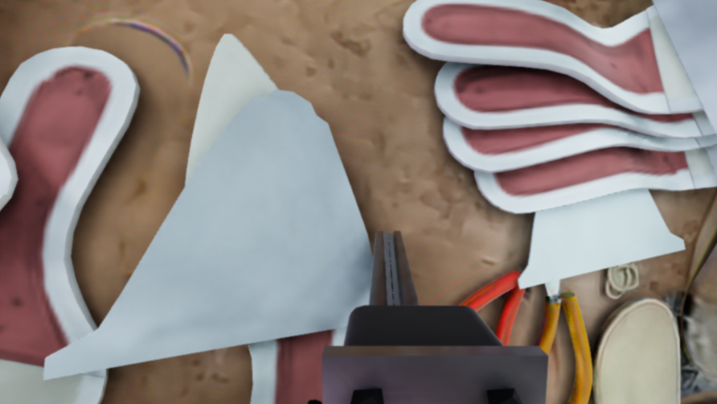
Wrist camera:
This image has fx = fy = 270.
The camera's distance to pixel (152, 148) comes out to sixteen centimetres.
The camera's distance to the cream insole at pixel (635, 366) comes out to seventeen centimetres.
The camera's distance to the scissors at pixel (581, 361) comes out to sixteen centimetres.
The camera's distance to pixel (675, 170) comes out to eighteen centimetres.
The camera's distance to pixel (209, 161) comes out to eleven centimetres.
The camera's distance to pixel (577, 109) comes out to fifteen centimetres.
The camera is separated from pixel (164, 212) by sixteen centimetres.
